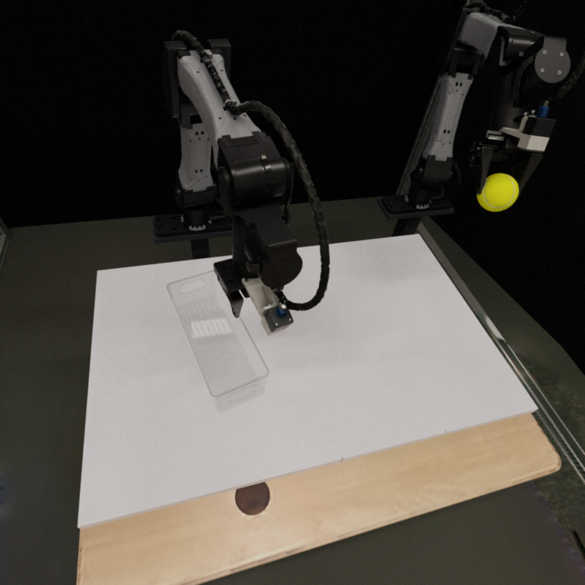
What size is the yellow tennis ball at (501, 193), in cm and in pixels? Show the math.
Actual span ≈ 5.9 cm
Opposite edges: (484, 184), (514, 201)
Apparent span = √((514 − 484)² + (201 − 184)²) = 34 px
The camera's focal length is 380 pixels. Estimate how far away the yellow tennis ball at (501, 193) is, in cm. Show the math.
Depth = focal length × actual span ÷ apparent span = 380 × 5.9 ÷ 34 = 65.9 cm
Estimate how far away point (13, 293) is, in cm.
158.2
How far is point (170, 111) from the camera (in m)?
0.61
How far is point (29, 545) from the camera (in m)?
1.06
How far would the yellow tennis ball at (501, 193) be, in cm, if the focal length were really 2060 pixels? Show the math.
Depth = focal length × actual span ÷ apparent span = 2060 × 5.9 ÷ 34 = 357.5 cm
